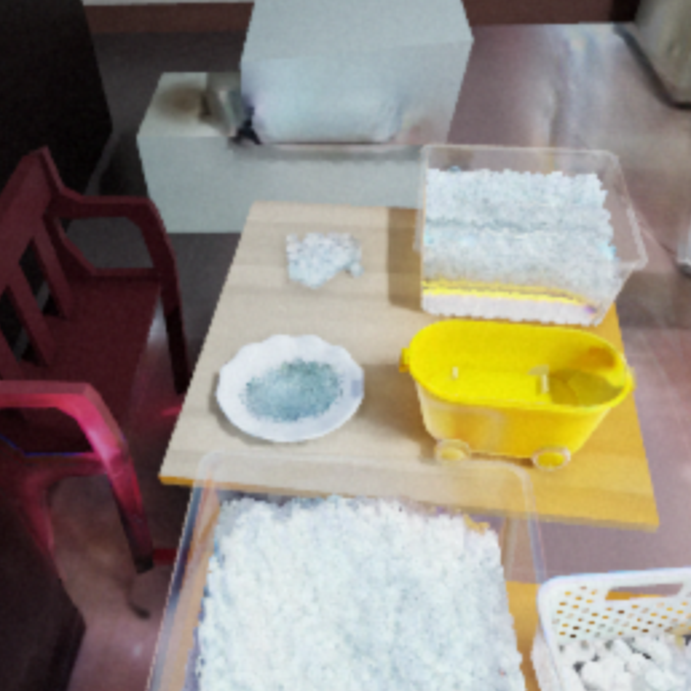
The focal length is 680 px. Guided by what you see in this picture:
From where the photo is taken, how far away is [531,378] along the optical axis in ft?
2.897

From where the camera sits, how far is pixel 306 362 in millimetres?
917

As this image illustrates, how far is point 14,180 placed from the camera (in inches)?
41.46

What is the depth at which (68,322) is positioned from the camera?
1187 millimetres

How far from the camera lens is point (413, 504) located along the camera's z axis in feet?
2.133

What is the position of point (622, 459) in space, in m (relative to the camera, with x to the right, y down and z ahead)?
(0.320, 0.143, 0.814)

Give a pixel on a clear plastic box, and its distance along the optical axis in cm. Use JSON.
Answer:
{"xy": [536, 646], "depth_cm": 52.3}

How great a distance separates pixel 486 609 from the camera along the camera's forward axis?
594 millimetres

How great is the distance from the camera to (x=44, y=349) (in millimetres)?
1089

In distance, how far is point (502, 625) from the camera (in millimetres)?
585

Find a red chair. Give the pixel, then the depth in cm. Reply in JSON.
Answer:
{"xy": [65, 419], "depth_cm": 102.1}
